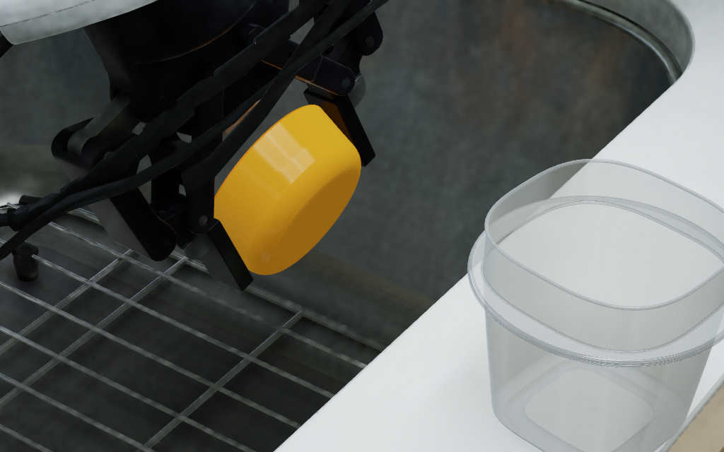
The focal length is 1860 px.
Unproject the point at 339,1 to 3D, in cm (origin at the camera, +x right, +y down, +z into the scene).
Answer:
(-0.7, -7.4, 61.2)

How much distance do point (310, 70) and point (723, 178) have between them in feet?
0.586

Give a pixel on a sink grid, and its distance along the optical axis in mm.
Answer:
(22, 263), 951 mm

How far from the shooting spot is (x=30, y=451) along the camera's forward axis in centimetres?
86.2

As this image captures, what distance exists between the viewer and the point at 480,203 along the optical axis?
855 mm

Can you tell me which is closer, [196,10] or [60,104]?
[196,10]

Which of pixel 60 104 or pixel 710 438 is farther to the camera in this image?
pixel 60 104

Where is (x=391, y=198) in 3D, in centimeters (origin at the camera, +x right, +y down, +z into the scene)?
(1.4, -1.3, 88.4)

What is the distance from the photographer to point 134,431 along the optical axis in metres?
0.872

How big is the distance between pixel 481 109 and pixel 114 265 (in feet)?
0.747

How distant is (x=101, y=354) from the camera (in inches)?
36.01

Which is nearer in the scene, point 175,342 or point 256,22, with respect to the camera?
point 256,22

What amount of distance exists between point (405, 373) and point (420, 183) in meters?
0.330

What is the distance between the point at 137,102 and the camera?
0.689 meters

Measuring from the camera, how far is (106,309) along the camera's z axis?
3.090 ft

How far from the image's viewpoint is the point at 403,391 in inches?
21.25

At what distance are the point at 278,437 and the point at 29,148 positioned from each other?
0.234m

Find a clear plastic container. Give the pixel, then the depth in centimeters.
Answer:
(623,243), 53.5 centimeters

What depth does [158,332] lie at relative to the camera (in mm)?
929
